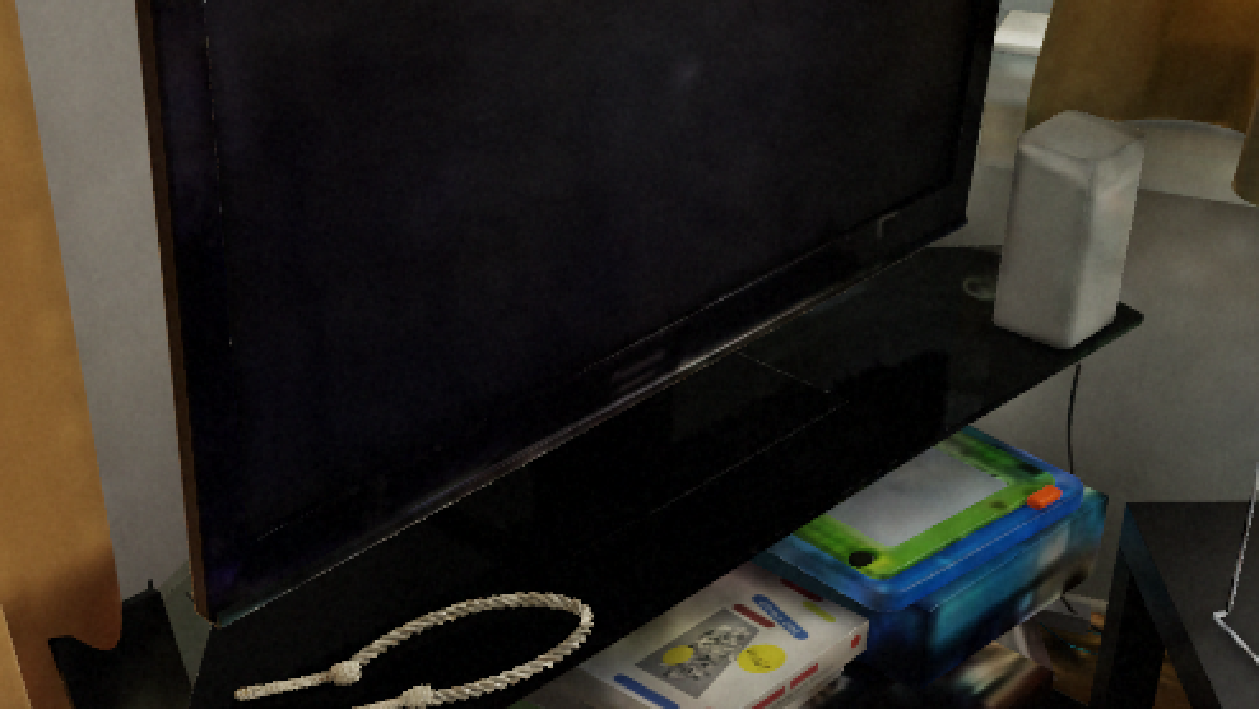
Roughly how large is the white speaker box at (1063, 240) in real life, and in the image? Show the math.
Actual size ≈ 23.5 cm
Edges: (1045, 343), (1086, 112)
Size in pixels = sqrt((1086 - 1045)^2 + (343 - 112)^2) = 235 px
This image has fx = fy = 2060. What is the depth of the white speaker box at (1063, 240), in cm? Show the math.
Distance from the camera = focal length * actual size / size in pixels = 2060 * 23.5 / 235 = 206.0 cm
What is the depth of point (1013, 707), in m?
2.253
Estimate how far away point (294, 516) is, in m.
1.650
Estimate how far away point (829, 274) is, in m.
2.048
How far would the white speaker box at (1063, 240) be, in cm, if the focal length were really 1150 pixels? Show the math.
Distance from the camera = focal length * actual size / size in pixels = 1150 * 23.5 / 235 = 115.0 cm
